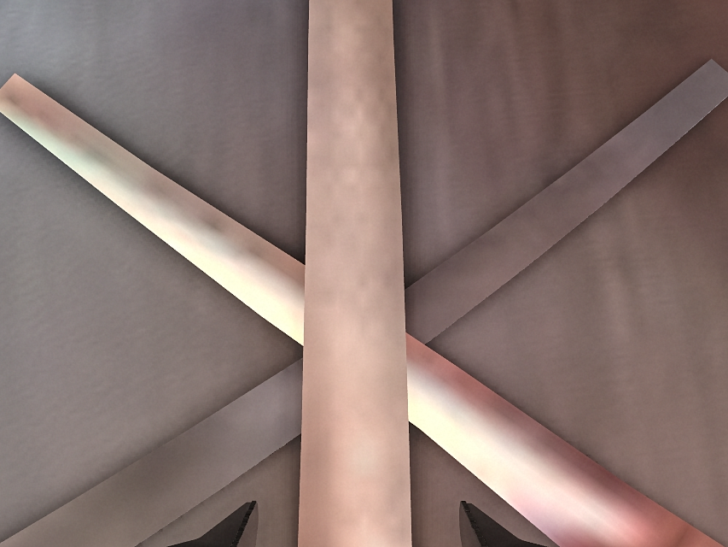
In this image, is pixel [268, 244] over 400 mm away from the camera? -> no
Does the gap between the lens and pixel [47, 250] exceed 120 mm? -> yes
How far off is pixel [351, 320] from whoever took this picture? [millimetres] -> 235
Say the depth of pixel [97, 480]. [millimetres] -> 227
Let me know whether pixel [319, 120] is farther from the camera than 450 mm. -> no
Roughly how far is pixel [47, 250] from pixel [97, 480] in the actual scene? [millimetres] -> 68
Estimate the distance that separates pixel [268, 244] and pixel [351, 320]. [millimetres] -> 33
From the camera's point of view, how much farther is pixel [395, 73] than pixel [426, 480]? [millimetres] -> 41
